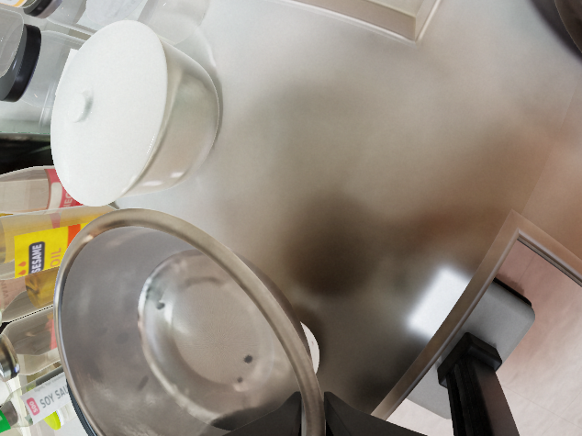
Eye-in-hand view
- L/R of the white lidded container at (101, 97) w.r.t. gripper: left
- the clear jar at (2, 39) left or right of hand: left
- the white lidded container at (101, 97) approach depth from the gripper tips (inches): 4.1
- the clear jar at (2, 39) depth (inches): 7.0
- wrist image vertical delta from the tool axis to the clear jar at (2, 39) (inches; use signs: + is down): -10.9
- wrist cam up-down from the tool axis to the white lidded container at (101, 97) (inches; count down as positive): -7.1
